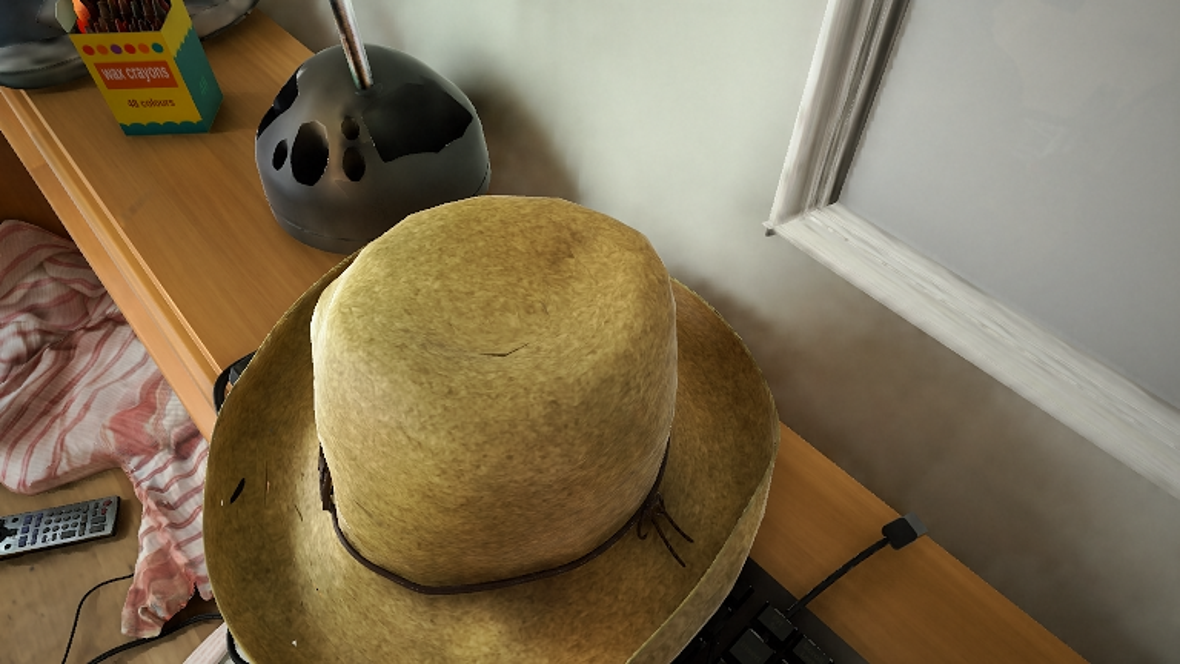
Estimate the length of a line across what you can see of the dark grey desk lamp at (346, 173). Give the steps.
Actual size ≈ 15.1 cm
Edges: (295, 238), (431, 67)
Size in the image = √((431 - 295)² + (238 - 67)²) = 218 px
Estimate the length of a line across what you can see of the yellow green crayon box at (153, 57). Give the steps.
Actual size ≈ 8.2 cm
Edges: (96, 82), (199, 38)
Size in the image = √((199 - 96)² + (82 - 38)²) = 112 px
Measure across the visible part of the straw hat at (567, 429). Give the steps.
Actual size ≈ 29.5 cm
Edges: (213, 429), (780, 429)
Size in the image = 780 - 213 = 567 px
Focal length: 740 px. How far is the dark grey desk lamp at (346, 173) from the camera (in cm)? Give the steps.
Distance = focal length × actual size / size in the image = 740 × 15.1 / 218 = 51.3 cm
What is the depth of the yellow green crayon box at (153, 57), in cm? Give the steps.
Distance = focal length × actual size / size in the image = 740 × 8.2 / 112 = 54.2 cm
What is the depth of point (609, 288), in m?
0.309
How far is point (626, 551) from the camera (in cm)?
33.1
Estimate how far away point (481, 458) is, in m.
0.259
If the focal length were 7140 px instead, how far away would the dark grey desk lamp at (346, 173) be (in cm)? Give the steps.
Distance = focal length × actual size / size in the image = 7140 × 15.1 / 218 = 494.6 cm
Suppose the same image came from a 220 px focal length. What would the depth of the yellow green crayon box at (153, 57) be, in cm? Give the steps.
Distance = focal length × actual size / size in the image = 220 × 8.2 / 112 = 16.1 cm
